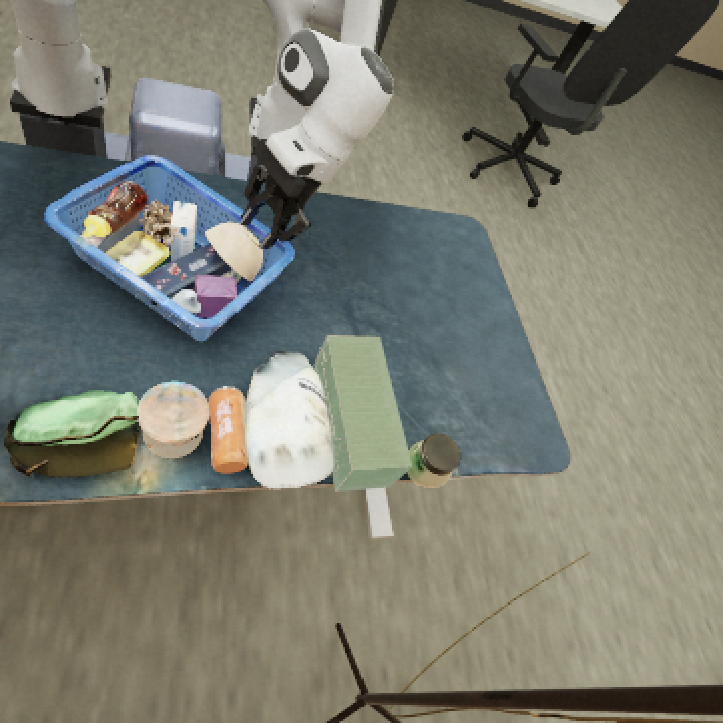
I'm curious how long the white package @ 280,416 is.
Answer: 9.5 inches
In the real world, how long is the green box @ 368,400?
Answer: 10.0 inches
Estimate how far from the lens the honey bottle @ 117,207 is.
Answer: 33.5 inches
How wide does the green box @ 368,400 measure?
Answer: 4.5 inches
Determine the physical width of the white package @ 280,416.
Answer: 5.3 inches
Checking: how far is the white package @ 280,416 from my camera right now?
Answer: 31.9 inches
